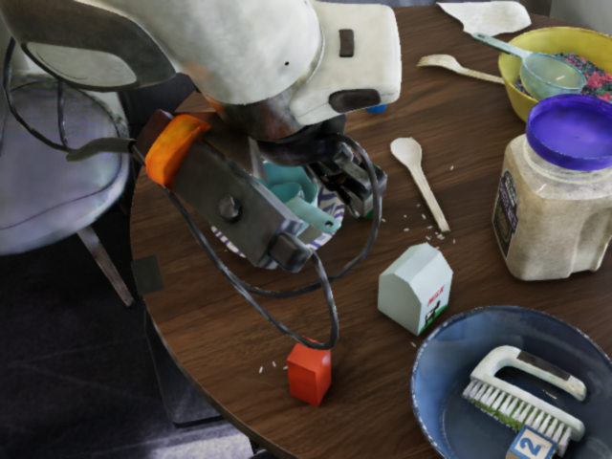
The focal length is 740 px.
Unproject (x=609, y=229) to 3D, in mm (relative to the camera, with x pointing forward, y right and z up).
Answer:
(729, 297, 0)

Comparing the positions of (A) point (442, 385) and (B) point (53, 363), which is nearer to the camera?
(A) point (442, 385)

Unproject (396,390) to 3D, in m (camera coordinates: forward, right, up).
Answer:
(0.693, 0.084, -0.150)

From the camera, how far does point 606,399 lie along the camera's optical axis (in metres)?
0.626

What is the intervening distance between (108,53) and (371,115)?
23.20 inches

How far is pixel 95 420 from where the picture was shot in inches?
74.24

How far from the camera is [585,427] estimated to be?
0.641 metres

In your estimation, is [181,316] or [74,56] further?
[181,316]

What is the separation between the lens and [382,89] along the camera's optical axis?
1.511ft

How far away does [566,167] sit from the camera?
0.660 metres

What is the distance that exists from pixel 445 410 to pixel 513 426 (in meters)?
0.060

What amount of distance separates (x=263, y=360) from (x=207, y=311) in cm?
8.5

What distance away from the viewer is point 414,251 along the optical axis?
0.714m

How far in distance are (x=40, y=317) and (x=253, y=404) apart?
62.63 inches

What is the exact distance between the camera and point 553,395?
0.678 m

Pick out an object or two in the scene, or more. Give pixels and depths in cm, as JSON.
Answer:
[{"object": "purple lid", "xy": [580, 120], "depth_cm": 70.3}, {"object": "beige fork", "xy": [446, 62], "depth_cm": 100.8}, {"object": "dish brush", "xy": [530, 411], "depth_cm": 63.8}, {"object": "red block", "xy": [316, 377], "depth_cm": 64.6}, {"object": "white paper towel", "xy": [476, 22], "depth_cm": 109.0}]

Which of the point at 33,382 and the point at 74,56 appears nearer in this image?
the point at 74,56

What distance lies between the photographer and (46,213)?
5.860 feet
